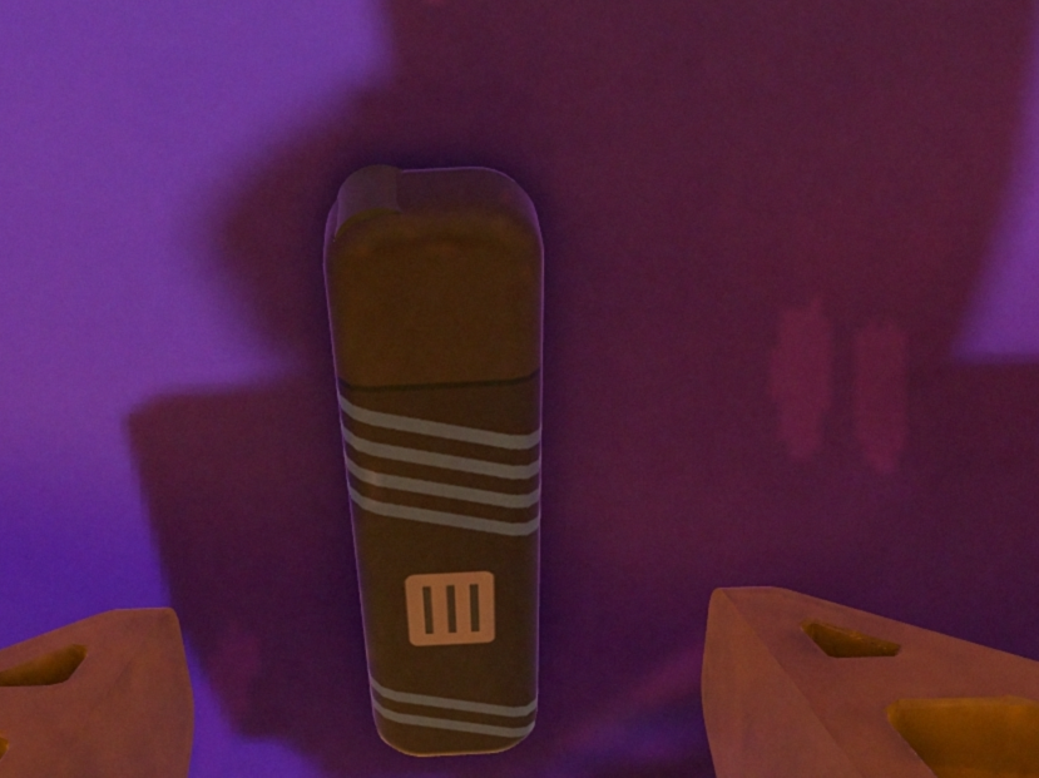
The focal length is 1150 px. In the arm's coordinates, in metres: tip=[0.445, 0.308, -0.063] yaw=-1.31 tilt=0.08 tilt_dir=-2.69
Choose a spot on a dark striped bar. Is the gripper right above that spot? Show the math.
Dark striped bar: pixel (424, 298)
Where the gripper would land: (435, 436)
Error right in the picture: about -0.001 m
Error up in the picture: about 0.017 m
Picture right, in the arm's axes = (cos(yaw), sin(yaw)) = (cos(-1.31), sin(-1.31)) = (0.258, -0.966)
Picture up, in the arm's axes = (-sin(yaw), cos(yaw)) = (0.966, 0.258)
Move = error right * picture right + error up * picture up = -0.001 * (0.258, -0.966) + 0.017 * (0.966, 0.258) = (0.016, 0.005) m
Goal = tip + move = (0.445, 0.308) + (0.016, 0.005) = (0.461, 0.313) m
Distance to move = sqrt(0.016^2 + 0.005^2) = 0.017 m
Lined up (within 0.02 m)? 0.017 < 0.02, so yes
